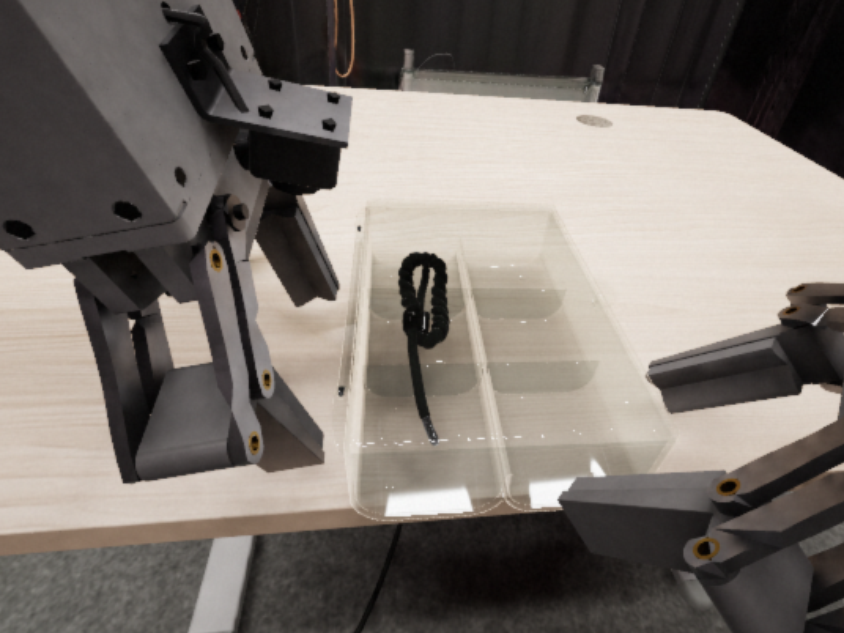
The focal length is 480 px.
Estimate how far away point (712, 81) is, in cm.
172.6
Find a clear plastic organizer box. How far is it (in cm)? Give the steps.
Pixel: (562, 391)
Endpoints: (340, 359), (638, 359)
Size in the image = 638 − 340 = 298 px
Real size ≈ 12.6 cm
Depth = focal length × real size / size in the image = 480 × 12.6 / 298 = 20.3 cm
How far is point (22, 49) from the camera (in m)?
0.076
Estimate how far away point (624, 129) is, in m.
0.629
